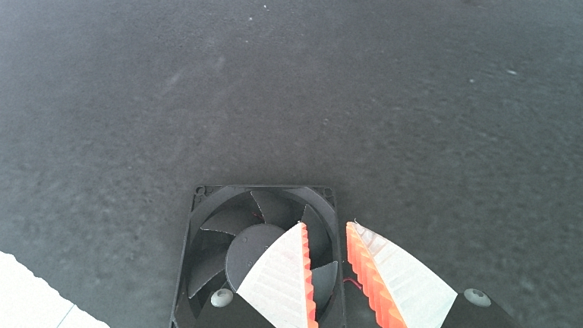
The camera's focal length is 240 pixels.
Operator: The spot at x=137, y=67: how do the jaws need to move on all three axes to get there (centimetres)? Format: JSON Use signs: + is right and down and forward.
Robot: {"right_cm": -16.5, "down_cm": -8.6, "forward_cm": 17.0}
Operator: Gripper vs the spot at x=136, y=122 in the camera picture: move up or move down to point straight at it? Format: JSON
Robot: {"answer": "up"}
Operator: Checking alignment with the spot at x=136, y=122: does the arm go left or right? Format: JSON
Robot: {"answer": "left"}
Operator: The distance from the gripper fingertips to the spot at x=58, y=316 is what (centimetres)? Format: JSON
Robot: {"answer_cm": 19.5}
Operator: Question for the scene: gripper goes 5.8 centimeters ahead in its facing direction — is the spot at x=136, y=122 still beyond it? Format: JSON
Robot: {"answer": true}
